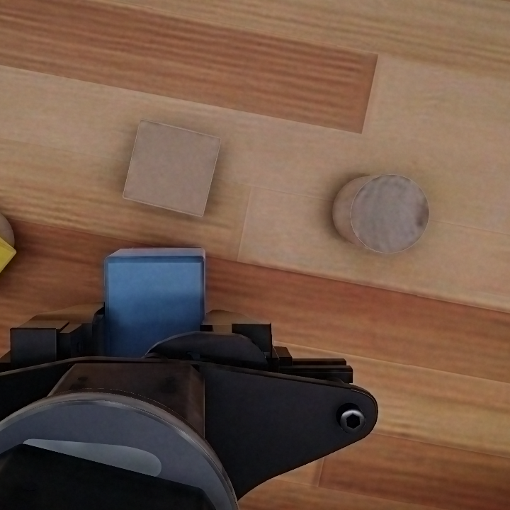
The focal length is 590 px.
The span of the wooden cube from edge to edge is 1in.
